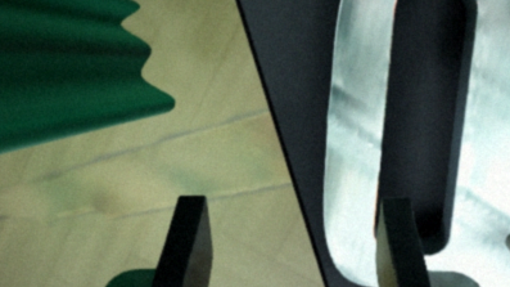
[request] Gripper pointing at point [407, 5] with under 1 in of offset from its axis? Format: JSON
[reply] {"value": false}
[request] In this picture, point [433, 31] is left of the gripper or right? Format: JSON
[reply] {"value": "right"}
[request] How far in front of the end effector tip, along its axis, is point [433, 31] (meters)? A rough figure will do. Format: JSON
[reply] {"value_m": 0.08}
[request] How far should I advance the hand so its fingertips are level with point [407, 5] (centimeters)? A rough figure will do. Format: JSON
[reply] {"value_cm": 9}
